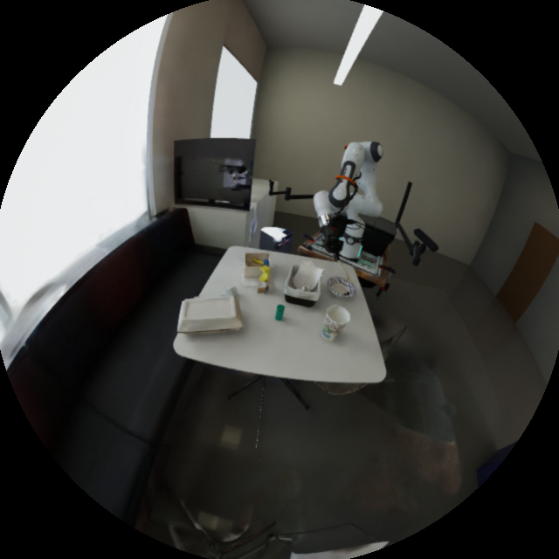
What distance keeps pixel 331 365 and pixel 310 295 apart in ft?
0.92

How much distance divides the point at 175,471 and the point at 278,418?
738 millimetres

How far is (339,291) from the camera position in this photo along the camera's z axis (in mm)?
937

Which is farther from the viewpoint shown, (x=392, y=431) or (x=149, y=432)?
(x=392, y=431)

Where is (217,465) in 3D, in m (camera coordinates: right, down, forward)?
(-0.346, 1.048, 0.726)

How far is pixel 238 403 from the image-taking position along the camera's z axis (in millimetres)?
1075

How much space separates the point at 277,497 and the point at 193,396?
82.2 centimetres

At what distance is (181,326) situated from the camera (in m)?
0.58

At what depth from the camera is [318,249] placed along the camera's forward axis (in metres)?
1.24

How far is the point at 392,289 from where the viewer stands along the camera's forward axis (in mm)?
2304

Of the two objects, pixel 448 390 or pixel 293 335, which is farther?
pixel 448 390

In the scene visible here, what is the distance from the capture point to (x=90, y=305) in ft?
2.05

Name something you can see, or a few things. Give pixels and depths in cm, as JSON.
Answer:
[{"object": "coffee cup", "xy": [334, 314], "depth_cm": 70.1}, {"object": "white napkins", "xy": [301, 278], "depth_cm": 89.7}, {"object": "takeout container", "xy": [220, 319], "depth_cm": 61.6}, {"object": "bowl", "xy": [343, 283], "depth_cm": 96.8}]

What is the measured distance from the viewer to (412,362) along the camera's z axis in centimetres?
143.3

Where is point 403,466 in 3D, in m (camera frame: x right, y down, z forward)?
(0.834, 1.256, 0.706)

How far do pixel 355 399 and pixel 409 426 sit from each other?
52.2cm

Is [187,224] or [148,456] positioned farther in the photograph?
[187,224]

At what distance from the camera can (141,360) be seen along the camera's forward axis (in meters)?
0.73
